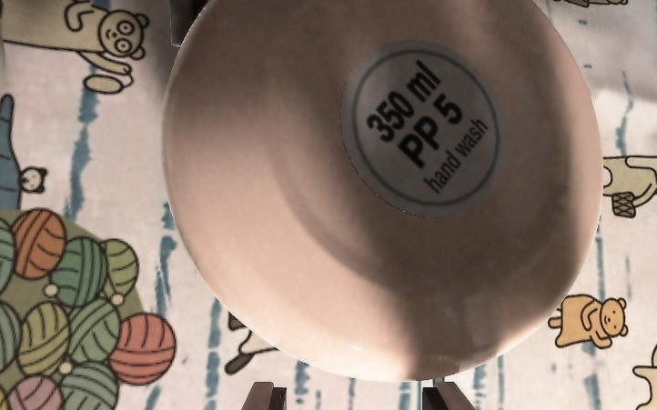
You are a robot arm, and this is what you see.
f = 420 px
Q: The pink cup at (391,230) — depth?
A: ~0.064 metres
Q: The spot at (580,85) — depth?
A: ~0.080 metres
Q: The spot at (455,196) — depth?
A: ~0.068 metres
Q: The spot at (530,320) — depth?
A: ~0.069 metres
Q: The spot at (556,281) — depth?
A: ~0.071 metres
Q: The spot at (268,130) — depth?
A: ~0.060 metres
Q: Where along the depth axis is the spot at (480,39), counting from the camera?
A: ~0.075 metres
